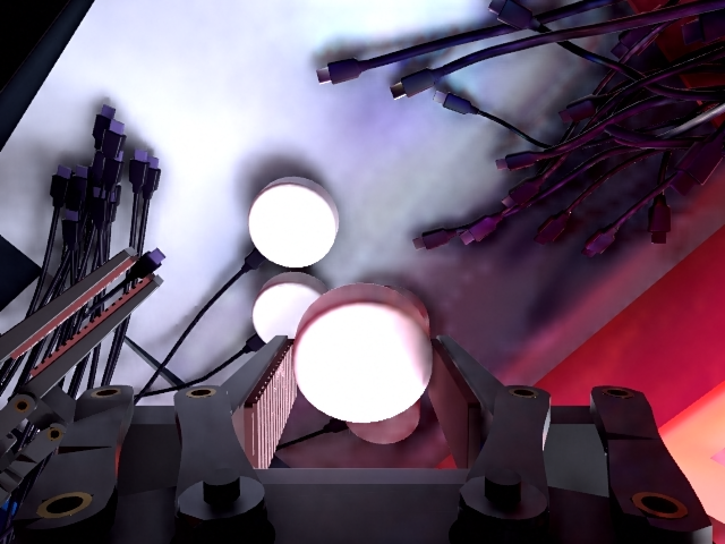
1. Next, the distance between point (x=272, y=445) and point (x=192, y=489). (in centimeters) Answer in JSON.
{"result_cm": 7.4}
2. In this picture, how far from the camera is point (x=544, y=234) in centimeters? Answer in JSON.
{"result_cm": 27.9}
3. camera to point (x=272, y=445) distance pls
(in centimeters) Answer in JSON.
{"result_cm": 13.7}
4. Work out how far point (x=239, y=415) is from the camera's viewpoint. (in centimeters) Answer in JSON.
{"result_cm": 11.3}
5. How do point (x=551, y=542) and point (x=48, y=75) compare, which is closer to the camera? Answer in JSON.
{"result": "point (x=551, y=542)"}
6. What's the depth of point (x=192, y=489) in this frame in centimeters? Answer in JSON.
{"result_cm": 6.5}
7. Work out how far point (x=440, y=77) is from the camera's viewpoint. (in centimeters) Answer in JSON.
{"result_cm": 25.3}
